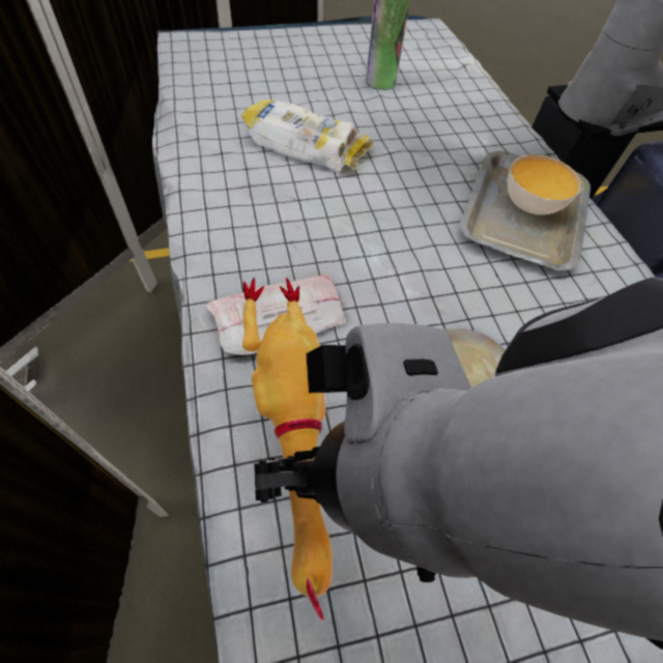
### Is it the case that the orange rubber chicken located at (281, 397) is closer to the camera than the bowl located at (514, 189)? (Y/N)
Y

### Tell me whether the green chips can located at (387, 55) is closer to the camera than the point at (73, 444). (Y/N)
N

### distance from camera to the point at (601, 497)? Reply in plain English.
Its depth is about 4.6 inches.

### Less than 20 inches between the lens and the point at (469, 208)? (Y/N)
N

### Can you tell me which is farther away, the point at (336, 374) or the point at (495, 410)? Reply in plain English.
I think the point at (336, 374).

